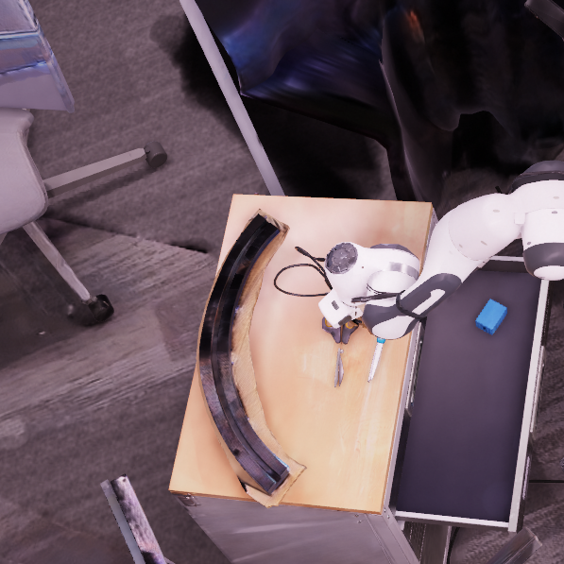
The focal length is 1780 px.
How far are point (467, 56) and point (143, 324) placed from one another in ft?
3.866

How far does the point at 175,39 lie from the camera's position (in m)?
5.352

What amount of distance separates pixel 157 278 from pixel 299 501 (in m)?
1.486

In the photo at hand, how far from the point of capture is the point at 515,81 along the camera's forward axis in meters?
4.659

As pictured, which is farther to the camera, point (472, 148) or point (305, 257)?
point (472, 148)

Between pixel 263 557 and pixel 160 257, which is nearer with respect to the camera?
pixel 263 557

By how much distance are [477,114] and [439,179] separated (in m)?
0.276

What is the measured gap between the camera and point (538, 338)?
3814 millimetres

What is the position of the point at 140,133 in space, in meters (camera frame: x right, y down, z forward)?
(-0.417, -0.437, 5.229)

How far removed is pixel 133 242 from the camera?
199.43 inches

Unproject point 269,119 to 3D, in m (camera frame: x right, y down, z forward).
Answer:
(-0.036, -0.469, 5.139)

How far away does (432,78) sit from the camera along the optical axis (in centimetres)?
456.3

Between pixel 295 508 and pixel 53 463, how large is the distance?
51.94 inches

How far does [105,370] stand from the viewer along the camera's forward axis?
16.079 feet

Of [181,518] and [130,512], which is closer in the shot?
[130,512]

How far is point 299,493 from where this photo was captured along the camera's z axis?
3.640 metres

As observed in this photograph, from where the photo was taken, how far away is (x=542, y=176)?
317.4 cm

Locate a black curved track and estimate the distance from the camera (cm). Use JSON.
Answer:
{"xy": [226, 383], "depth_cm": 370.7}
